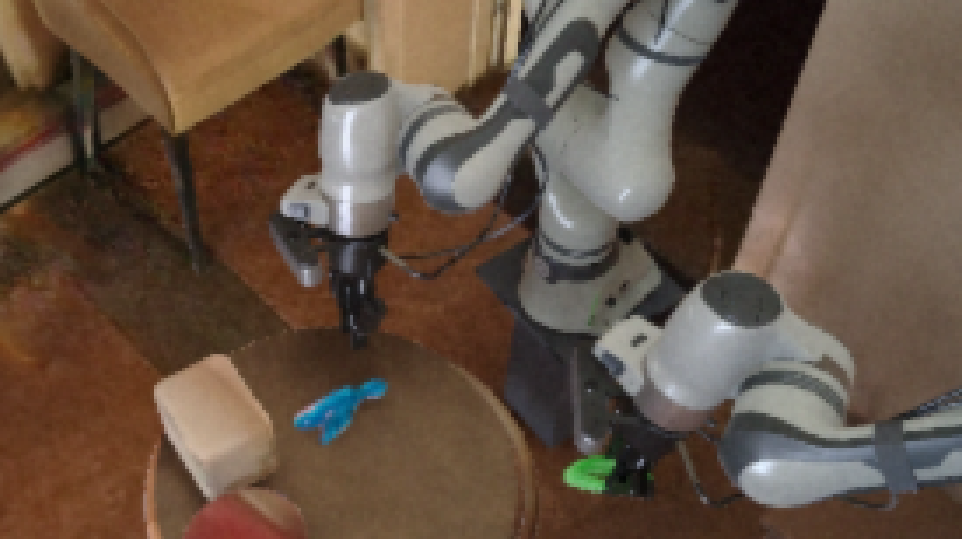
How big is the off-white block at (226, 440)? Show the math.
Actual size ≈ 16.1 cm
Edge pixels: (185, 369), (250, 482)
Apparent size = √((250 - 185)² + (482 - 369)²) = 130 px
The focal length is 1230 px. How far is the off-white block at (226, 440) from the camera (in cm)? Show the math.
Distance from the camera = focal length × actual size / apparent size = 1230 × 16.1 / 130 = 152.3 cm
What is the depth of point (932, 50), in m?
1.51
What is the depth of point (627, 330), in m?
1.27
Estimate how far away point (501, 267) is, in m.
1.95
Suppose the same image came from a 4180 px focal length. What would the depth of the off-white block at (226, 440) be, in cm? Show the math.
Distance from the camera = focal length × actual size / apparent size = 4180 × 16.1 / 130 = 517.7 cm
